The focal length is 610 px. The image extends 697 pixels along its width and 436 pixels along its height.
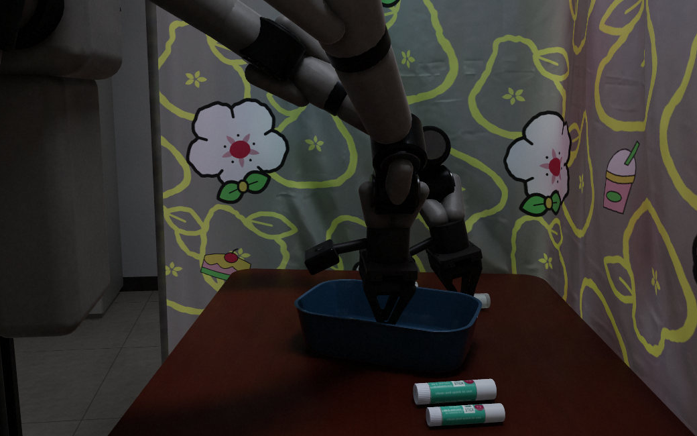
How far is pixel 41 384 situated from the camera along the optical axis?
2.301 m

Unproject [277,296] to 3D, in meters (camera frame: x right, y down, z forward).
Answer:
(-0.121, 0.134, 1.050)

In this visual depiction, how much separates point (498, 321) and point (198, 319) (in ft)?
1.516

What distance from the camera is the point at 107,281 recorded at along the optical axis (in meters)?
0.791

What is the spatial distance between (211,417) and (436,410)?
23.9cm

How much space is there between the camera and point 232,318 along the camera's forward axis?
37.17 inches

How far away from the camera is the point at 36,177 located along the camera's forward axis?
0.623 metres

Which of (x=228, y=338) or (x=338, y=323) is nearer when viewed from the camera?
(x=338, y=323)

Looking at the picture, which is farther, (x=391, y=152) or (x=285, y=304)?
(x=285, y=304)

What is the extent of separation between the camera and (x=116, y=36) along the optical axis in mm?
725

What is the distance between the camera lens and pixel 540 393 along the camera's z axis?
2.355 feet

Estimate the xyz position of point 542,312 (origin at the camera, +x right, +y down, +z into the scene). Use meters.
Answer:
(0.312, 0.152, 0.985)

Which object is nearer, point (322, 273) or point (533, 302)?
point (533, 302)

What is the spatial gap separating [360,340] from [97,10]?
1.596ft

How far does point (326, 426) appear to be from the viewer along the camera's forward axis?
64.0 cm

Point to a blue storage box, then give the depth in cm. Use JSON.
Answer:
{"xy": [436, 328], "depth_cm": 89.1}

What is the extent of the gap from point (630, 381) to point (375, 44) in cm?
51.7

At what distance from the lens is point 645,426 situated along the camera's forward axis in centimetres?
64.9
